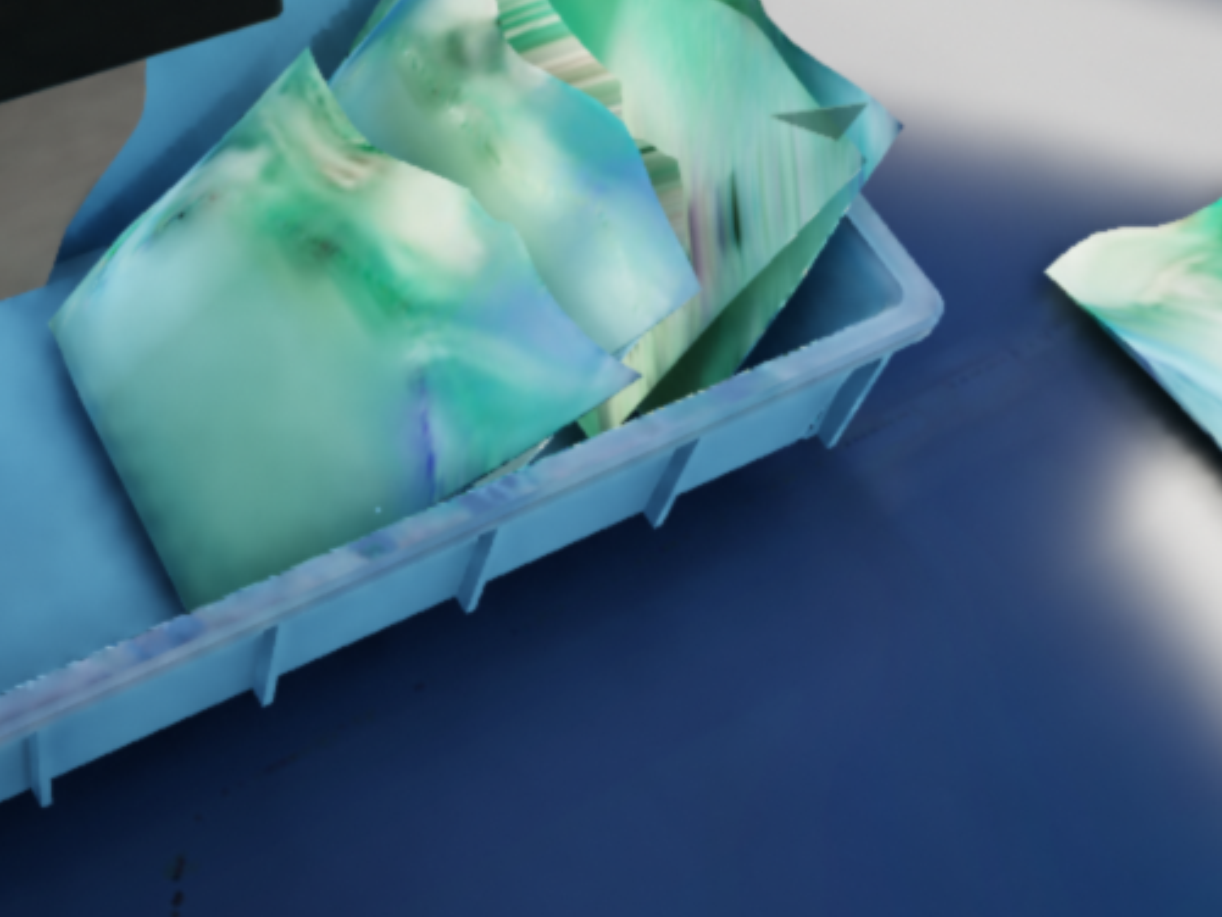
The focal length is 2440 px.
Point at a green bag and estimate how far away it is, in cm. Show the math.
Location: (279, 374)
Edge pixels: (134, 503), (480, 207)
Size in the image = √((480 - 134)² + (503 - 207)²) = 455 px
Real size ≈ 5.8 cm
Depth = focal length · real size / size in the image = 2440 · 5.8 / 455 = 31.1 cm
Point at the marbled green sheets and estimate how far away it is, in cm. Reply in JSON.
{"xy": [410, 74], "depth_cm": 31.9}
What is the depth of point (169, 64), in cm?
32.4
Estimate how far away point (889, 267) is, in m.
0.303
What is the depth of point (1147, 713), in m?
0.324
